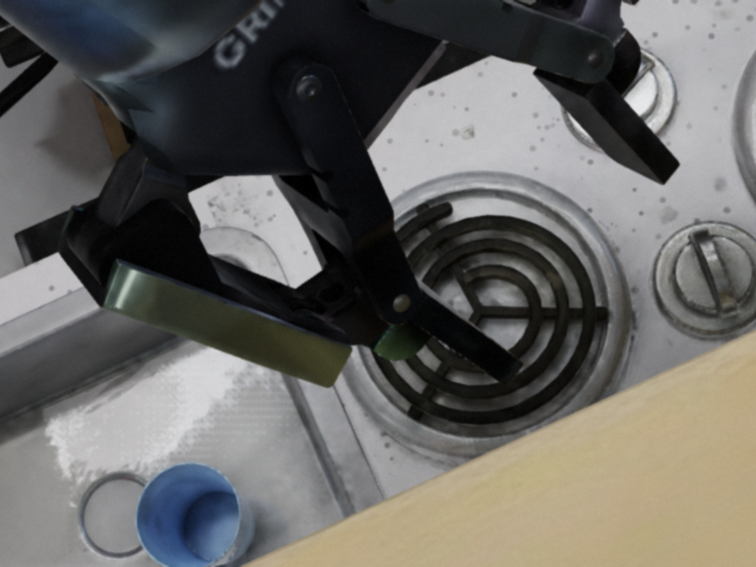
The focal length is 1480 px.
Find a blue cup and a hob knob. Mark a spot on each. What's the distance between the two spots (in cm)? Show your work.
Blue cup: pixel (169, 528), depth ≈ 70.7 cm
Hob knob: pixel (699, 267), depth ≈ 65.4 cm
Difference across the image ≈ 27.2 cm
Depth difference = 70.7 - 65.4 = 5.3 cm
Straight-line distance = √(difference across the image² + depth difference²) = √(27.2² + 5.3²) = 27.7 cm
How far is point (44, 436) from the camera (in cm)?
74.6
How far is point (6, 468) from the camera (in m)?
0.744
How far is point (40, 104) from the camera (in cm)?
132.8
